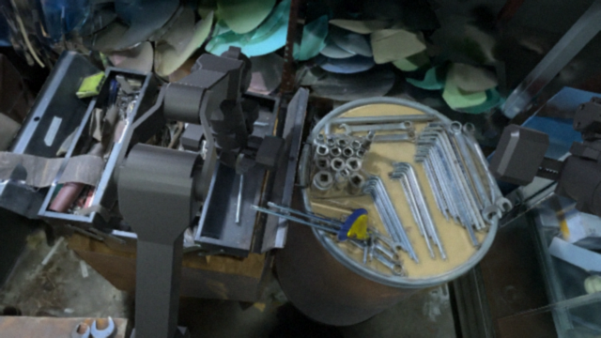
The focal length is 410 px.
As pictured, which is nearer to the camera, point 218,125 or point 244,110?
point 218,125

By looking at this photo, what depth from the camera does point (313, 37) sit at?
1061 millimetres

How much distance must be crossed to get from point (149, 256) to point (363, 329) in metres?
0.960

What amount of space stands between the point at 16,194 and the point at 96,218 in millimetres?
143

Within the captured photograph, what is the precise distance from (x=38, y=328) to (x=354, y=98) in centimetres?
82.4

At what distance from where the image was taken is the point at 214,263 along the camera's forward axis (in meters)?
0.866

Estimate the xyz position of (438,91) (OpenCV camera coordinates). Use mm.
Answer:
(409, -230, 1231)

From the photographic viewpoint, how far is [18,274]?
1.180 m

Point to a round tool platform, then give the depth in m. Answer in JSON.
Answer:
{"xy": [428, 266], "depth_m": 0.740}

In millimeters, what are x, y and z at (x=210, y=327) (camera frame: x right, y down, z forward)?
(-255, 450, 1177)

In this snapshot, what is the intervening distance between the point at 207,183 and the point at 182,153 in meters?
0.037

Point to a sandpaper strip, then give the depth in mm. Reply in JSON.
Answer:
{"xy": [38, 170], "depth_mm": 759}

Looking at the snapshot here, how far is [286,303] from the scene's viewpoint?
123.3 centimetres

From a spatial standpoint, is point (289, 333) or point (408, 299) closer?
point (289, 333)

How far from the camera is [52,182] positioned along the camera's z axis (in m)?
0.751

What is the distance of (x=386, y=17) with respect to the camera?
3.464ft

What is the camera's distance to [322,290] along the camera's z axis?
3.088 feet

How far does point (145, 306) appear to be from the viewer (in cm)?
44.1

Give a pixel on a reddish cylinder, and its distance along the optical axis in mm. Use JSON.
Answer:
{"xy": [58, 207], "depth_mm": 737}

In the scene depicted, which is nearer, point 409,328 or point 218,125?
point 218,125
